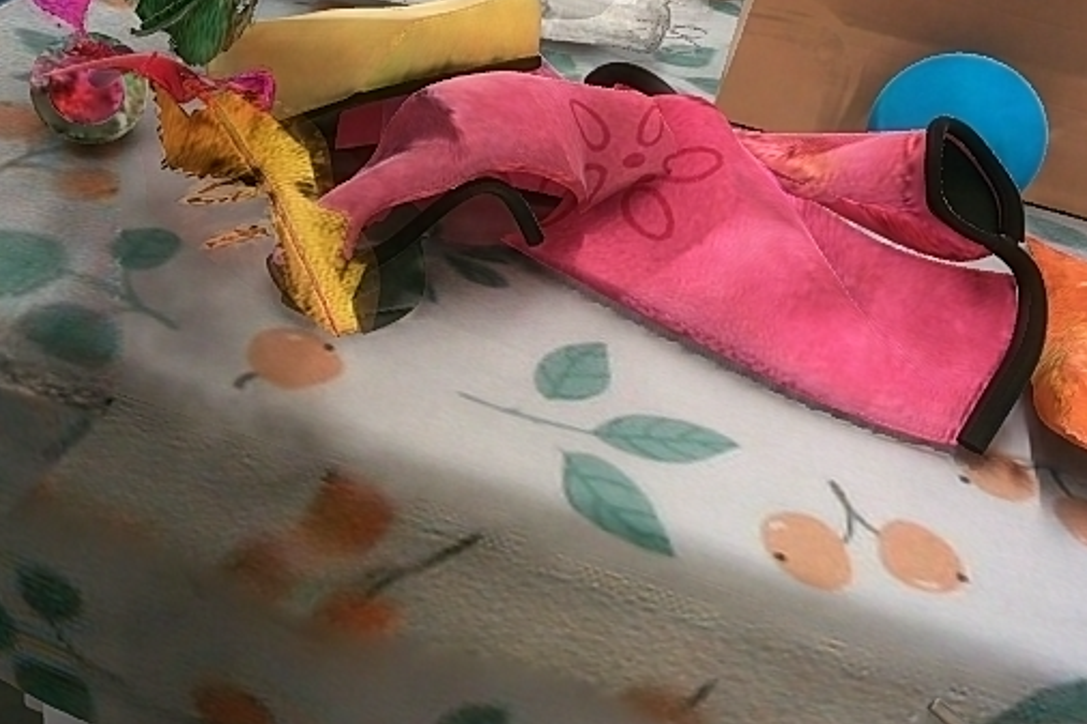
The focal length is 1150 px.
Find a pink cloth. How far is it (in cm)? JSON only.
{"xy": [813, 288], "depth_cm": 32.7}
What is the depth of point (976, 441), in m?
0.312
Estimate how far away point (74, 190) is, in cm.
36.4
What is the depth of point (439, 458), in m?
0.284
